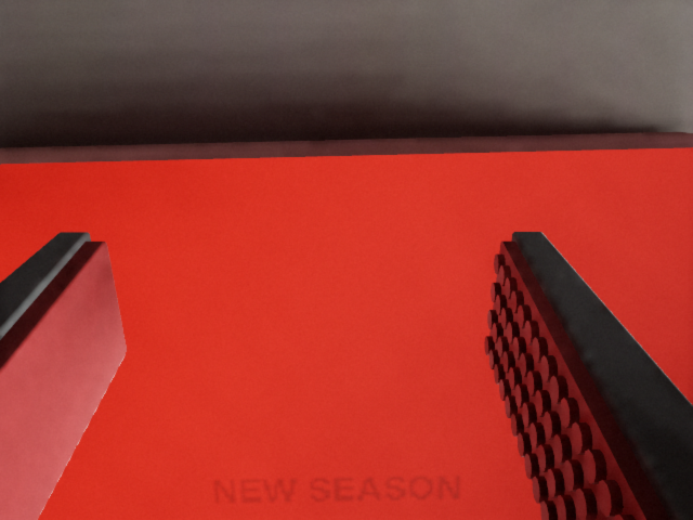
**Question:** Estimate how far from the lens pixel column 585, row 438 is. Use inches. Format: JSON
**Answer:** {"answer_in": 2.5}

**Question:** Report the depth difference of pixel column 456, row 312 with respect to pixel column 641, row 380. Use inches. Format: JSON
**Answer:** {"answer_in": 4.4}

**Question:** What is the distance between the camera and pixel column 406, row 95, in inches? Format: JSON
**Answer:** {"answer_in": 10.7}

